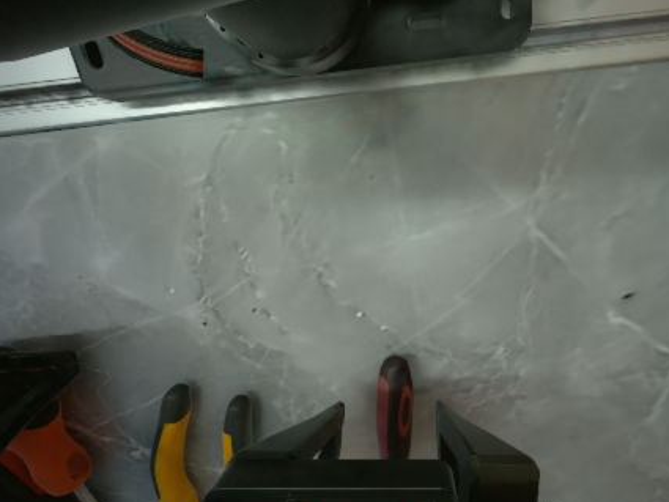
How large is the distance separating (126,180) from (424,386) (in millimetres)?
200

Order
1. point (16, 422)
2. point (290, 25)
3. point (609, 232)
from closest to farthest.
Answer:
point (290, 25) < point (609, 232) < point (16, 422)

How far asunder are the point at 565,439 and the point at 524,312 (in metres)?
0.101

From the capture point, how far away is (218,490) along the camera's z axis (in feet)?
0.310

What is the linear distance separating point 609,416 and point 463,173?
0.613ft

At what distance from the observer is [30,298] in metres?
0.220

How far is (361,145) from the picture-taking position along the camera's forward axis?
0.513ft

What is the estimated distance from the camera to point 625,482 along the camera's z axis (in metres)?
0.174

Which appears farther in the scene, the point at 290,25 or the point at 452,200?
the point at 452,200

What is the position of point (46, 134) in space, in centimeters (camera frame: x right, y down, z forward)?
(-13.5, -5.8, 19.0)

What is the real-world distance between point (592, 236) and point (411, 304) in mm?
107

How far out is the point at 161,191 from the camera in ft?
0.608

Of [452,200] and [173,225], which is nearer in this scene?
[452,200]

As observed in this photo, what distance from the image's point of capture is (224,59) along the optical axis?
152 mm

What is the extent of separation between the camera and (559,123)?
0.132 meters

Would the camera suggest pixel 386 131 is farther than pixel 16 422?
No

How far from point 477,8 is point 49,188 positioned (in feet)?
0.745

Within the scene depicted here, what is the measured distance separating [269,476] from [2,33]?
0.108 meters

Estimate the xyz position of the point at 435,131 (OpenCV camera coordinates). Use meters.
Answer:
(0.053, -0.060, 0.146)

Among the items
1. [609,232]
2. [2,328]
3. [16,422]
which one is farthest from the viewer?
[2,328]

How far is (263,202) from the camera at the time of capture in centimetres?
17.5

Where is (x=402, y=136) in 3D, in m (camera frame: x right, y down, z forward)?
(0.037, -0.058, 0.151)

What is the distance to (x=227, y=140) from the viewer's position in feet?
0.560
